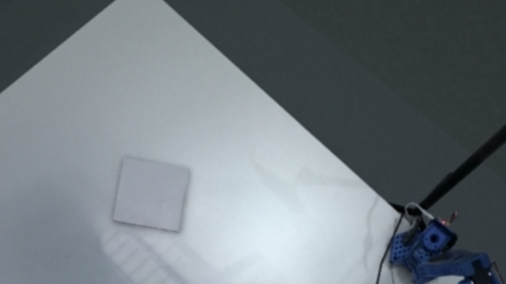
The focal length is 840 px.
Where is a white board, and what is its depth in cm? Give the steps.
Pixel: (146, 198)
Opposite edges: (117, 189), (184, 200)
Span in the image = sqrt((184 - 117)**2 + (200 - 189)**2) = 68 px
Physical span ~ 13.5 cm
Depth = focal length * physical span / span in the image = 840 * 13.5 / 68 = 166.8 cm
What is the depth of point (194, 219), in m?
1.662
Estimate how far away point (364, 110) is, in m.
2.548
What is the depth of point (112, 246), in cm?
164.6
